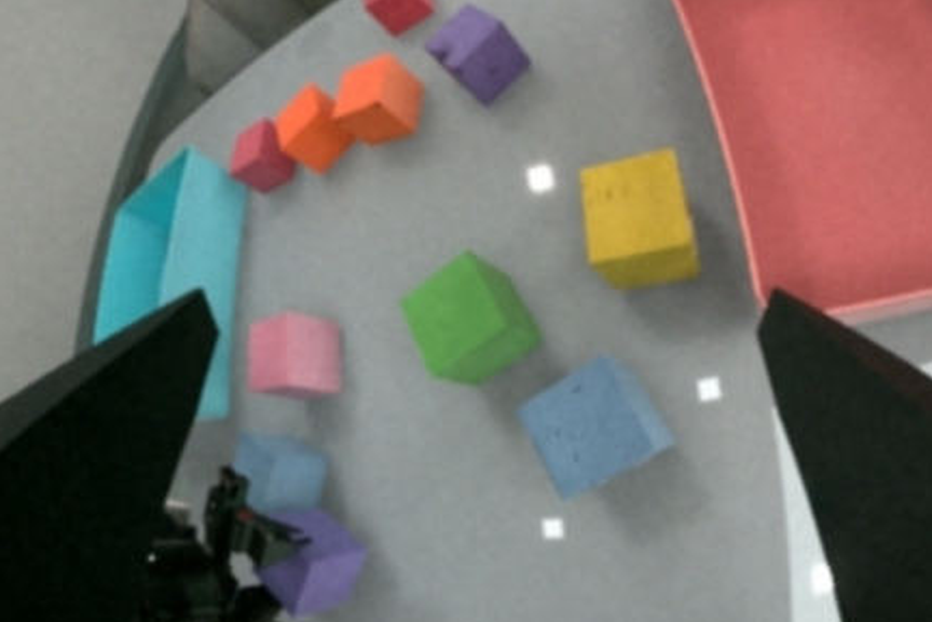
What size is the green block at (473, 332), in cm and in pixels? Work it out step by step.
True size ≈ 8.1 cm
Edges: (435, 274), (499, 371)
Apparent size = sqrt((499 - 435)^2 + (371 - 274)^2) = 116 px
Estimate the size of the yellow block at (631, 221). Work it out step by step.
True size ≈ 6.1 cm
Edges: (584, 229), (690, 212)
Apparent size = sqrt((690 - 584)^2 + (229 - 212)^2) = 107 px
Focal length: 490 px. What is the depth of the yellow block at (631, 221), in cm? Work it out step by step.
Depth = focal length * true size / apparent size = 490 * 6.1 / 107 = 27.9 cm
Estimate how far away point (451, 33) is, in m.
0.383
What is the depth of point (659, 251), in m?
0.253
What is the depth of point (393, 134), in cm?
45.3
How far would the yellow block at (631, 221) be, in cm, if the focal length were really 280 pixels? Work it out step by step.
Depth = focal length * true size / apparent size = 280 * 6.1 / 107 = 16.0 cm
